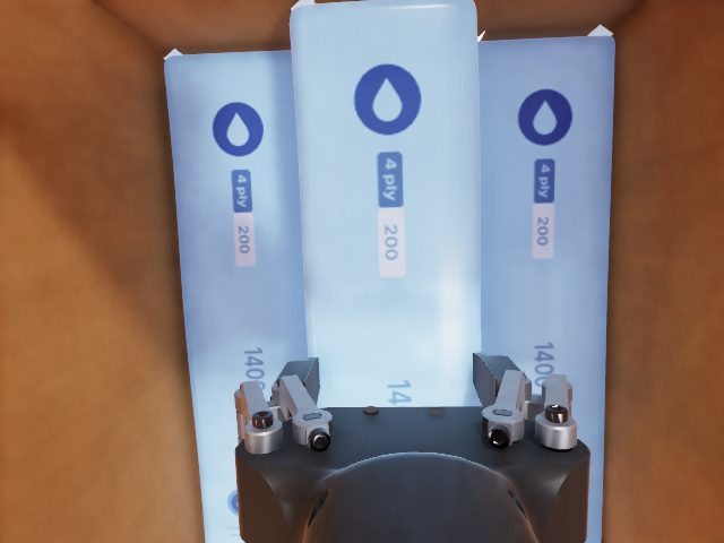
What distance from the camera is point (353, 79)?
19.6 cm

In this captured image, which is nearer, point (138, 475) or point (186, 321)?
point (138, 475)

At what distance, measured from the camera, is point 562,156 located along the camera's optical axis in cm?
24.9

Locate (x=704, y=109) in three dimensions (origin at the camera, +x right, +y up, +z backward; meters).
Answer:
(0.137, 0.065, -0.178)

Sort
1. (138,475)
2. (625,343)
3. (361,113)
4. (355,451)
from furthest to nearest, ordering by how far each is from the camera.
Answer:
(625,343), (138,475), (361,113), (355,451)

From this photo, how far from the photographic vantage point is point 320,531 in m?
0.081

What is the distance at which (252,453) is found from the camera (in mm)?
115

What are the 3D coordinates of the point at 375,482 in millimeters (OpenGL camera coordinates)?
(2, -40, -84)

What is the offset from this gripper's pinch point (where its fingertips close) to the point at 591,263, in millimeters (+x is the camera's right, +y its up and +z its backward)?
(115, 49, -22)

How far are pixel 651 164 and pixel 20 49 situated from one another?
0.265 m

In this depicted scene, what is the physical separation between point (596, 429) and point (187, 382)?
25.1cm

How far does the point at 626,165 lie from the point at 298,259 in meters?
0.186

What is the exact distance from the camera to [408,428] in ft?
0.419

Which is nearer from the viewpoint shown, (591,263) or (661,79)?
(661,79)

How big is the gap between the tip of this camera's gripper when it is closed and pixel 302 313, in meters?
0.064

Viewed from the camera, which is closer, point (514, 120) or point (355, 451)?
point (355, 451)

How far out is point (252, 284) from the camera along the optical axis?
264 mm

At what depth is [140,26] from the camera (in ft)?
0.734

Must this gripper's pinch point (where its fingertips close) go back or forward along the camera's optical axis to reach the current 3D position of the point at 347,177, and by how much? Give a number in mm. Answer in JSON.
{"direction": "back", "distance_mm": 33}

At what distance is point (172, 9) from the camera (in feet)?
0.680

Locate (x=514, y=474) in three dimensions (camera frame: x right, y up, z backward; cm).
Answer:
(3.5, -4.7, -10.4)

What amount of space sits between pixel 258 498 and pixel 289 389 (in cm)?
3.8

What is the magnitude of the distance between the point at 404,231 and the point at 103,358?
5.69 inches

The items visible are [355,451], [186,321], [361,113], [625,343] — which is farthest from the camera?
[186,321]

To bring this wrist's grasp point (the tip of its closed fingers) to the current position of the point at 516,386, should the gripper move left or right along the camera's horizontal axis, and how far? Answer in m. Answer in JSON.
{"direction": "right", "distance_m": 0.031}

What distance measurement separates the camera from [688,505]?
19.5 centimetres

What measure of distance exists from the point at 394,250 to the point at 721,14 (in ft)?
0.501
